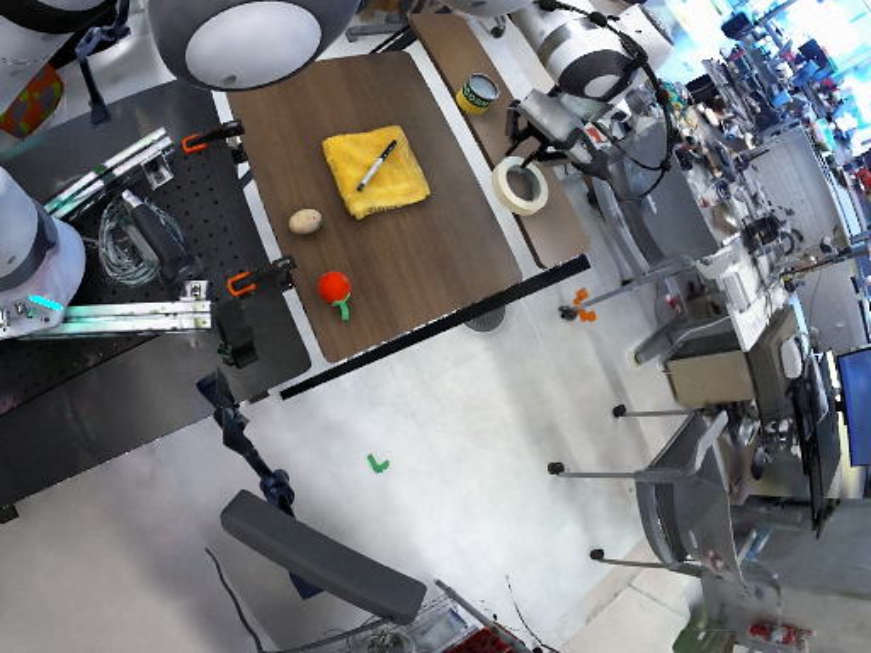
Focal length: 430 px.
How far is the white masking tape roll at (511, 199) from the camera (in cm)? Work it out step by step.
True size ≈ 11.1 cm
Edge pixels: (497, 165), (540, 208)
Apparent size = √((540 − 497)² + (208 − 165)²) = 61 px
Distance from the camera = focal length × true size / apparent size = 430 × 11.1 / 61 = 78.2 cm
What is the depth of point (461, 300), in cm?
83.4
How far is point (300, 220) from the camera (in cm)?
70.1
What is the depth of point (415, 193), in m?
0.820
